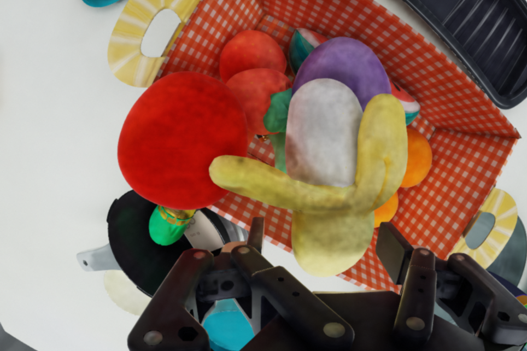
- the black tray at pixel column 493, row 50 from gripper fingertips (inches): 11.9
- TCP to the spot at pixel column 40, row 122 along tool axis (inches): 4.9
- the spot at pixel column 40, row 122 in-plane fingertip correction (inches; count right and up as positive): -13.2, +3.1
- the spot at pixel column 508, row 263 L-R distance from jaws (inches; use signs: + is right): +12.4
- the spot at pixel column 508, row 263 up/down from approach axis (gripper frame) (inches; use signs: + is up): -4.8
